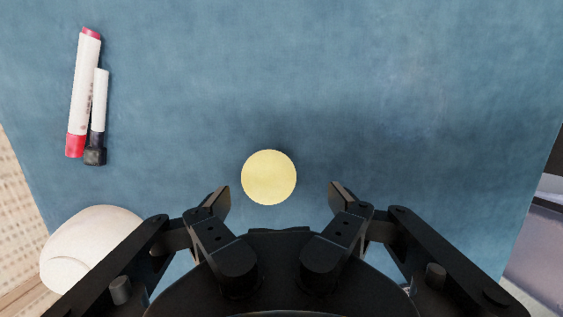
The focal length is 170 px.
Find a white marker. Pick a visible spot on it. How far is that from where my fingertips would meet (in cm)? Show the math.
Where the fingertips would meet: at (279, 192), depth ≈ 15.2 cm
White marker: at (85, 84), depth ≈ 18.3 cm
Forward = object depth - fingertip depth = 18.3 - 15.2 = 3.1 cm
Right of the fingertips ≈ -21.0 cm
Down from the fingertips ≈ -11.0 cm
Total distance = √(forward² + right² + down²) = √(3.1² + (-21.0)² + (-11.0)²) = 23.9 cm
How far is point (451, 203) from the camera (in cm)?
25.0
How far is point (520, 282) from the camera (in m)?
0.379
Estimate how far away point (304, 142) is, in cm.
21.9
